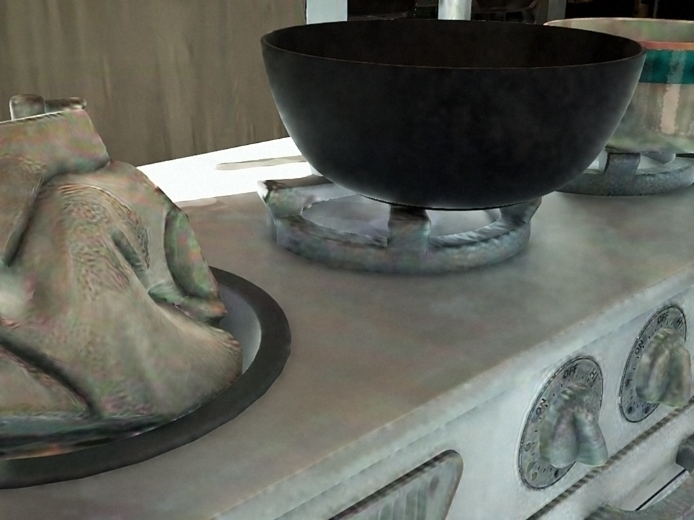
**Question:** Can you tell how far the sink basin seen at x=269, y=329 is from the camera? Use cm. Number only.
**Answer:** 30.1

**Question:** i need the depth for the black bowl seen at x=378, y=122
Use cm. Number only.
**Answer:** 31.3

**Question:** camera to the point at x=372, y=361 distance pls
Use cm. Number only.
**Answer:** 28.4

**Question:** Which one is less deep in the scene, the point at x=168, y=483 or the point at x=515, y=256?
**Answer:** point at x=168, y=483

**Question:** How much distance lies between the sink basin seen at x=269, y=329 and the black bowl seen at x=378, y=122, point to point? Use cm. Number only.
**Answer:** 8.8

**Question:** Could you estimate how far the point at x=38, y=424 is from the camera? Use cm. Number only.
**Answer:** 22.6

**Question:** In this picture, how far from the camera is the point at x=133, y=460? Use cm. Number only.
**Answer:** 22.8

